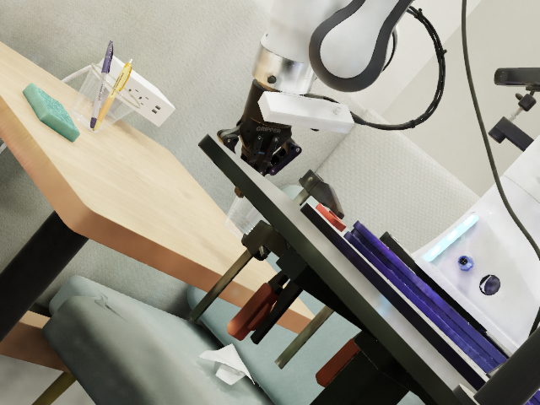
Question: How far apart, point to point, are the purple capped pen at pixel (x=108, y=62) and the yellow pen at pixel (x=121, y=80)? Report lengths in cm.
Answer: 3cm

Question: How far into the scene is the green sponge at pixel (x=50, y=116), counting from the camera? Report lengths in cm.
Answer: 135cm

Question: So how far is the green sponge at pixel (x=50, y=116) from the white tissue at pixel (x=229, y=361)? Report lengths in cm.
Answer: 99cm

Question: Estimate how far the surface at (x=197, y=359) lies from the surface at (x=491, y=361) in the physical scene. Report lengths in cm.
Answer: 118cm

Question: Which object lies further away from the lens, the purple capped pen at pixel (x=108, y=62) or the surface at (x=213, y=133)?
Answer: the surface at (x=213, y=133)

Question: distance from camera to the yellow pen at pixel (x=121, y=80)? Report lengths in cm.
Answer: 159cm

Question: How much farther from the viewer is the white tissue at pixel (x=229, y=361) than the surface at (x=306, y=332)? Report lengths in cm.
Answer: 75cm

